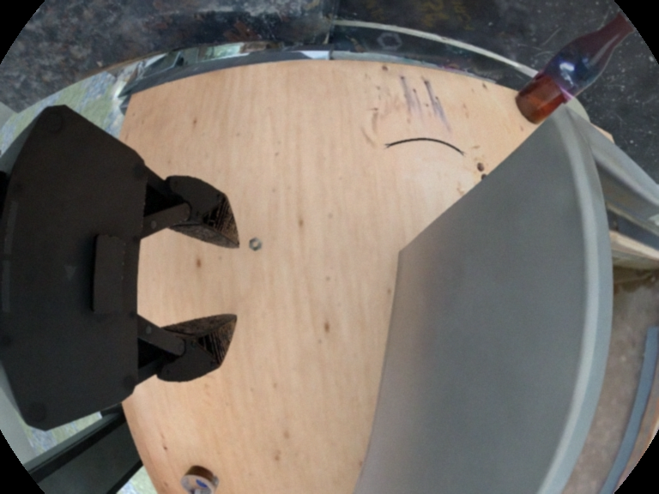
Prompt: Need depth of the brown bottle at 556,83 from the camera. I need it in cm. Roughly is fine. Reply in plain English.
Response: Close to 20 cm.

Prompt: Need depth of the tape roll at 191,472 from the camera. I need it in cm. Roughly is fine. Reply in plain English.
Response: Close to 18 cm.

Prompt: Need depth of point 384,406 from the camera. I need it in cm. Roughly is fine. Reply in plain English.
Response: Close to 17 cm.

Prompt: Need depth of point 513,213 from the camera. I need it in cm. Roughly is fine. Reply in plain English.
Response: Close to 6 cm.

Prompt: Need depth of point 492,185 from the camera. I need it in cm. Roughly is fine. Reply in plain English.
Response: Close to 7 cm.

Prompt: Need depth of point 190,378 from the camera. I need it in cm. Roughly is fine. Reply in plain English.
Response: Close to 11 cm.

